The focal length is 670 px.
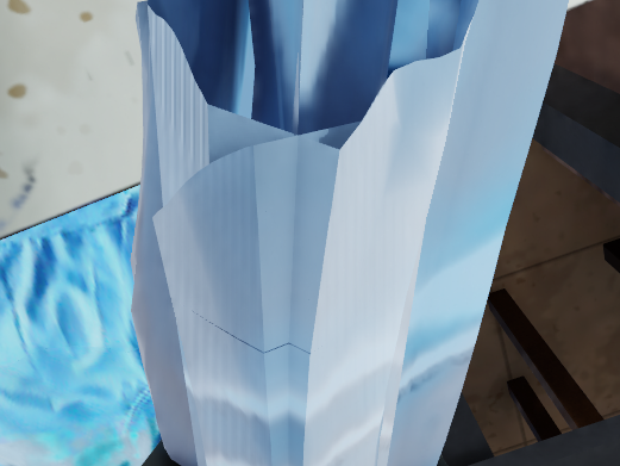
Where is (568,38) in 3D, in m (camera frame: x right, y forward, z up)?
(0.303, 0.787, 0.227)

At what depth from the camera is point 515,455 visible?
289mm

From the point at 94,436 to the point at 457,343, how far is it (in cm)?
56.3

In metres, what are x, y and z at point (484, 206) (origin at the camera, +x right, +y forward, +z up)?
(0.013, 0.049, 0.002)

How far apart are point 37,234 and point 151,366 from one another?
1.547 ft

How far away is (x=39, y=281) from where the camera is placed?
1.671ft

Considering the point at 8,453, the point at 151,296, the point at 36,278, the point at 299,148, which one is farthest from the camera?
the point at 8,453

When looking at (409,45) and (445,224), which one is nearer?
(445,224)

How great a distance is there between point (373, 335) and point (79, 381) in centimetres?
54.1

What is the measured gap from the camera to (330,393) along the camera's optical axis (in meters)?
0.04

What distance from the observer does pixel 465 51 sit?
1.58 inches

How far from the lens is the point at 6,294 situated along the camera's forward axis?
1.670 feet

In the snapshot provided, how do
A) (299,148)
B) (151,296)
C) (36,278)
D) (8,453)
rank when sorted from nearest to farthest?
(299,148) < (151,296) < (36,278) < (8,453)

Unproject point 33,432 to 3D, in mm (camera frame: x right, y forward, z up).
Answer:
(-225, 543, -162)

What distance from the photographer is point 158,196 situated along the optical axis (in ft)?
0.19

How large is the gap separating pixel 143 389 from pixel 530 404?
865 millimetres

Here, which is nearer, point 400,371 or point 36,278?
point 400,371

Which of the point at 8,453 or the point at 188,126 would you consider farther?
the point at 8,453

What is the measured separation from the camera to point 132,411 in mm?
539

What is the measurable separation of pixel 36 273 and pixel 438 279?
19.95 inches

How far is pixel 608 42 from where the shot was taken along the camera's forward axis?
69.5cm

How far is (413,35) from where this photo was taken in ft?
0.23

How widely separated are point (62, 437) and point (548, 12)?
0.58 metres
